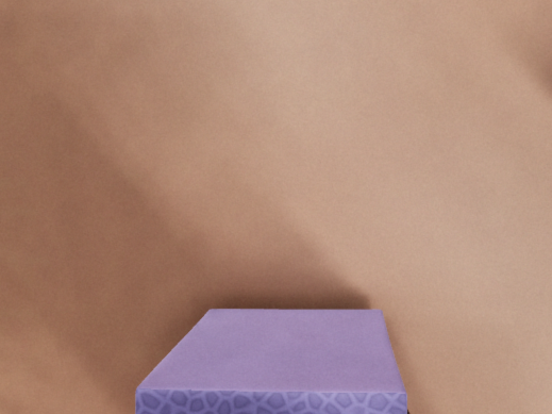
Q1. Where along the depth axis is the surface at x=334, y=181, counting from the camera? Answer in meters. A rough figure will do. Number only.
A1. 0.17

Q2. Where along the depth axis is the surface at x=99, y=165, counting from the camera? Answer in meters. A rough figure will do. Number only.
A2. 0.18

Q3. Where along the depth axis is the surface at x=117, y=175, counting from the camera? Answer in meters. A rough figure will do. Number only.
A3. 0.18

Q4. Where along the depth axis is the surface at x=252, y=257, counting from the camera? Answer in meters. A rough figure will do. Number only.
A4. 0.17

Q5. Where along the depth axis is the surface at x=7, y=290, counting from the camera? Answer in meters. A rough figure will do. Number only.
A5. 0.19

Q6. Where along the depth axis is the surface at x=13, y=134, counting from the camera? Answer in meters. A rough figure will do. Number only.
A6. 0.18

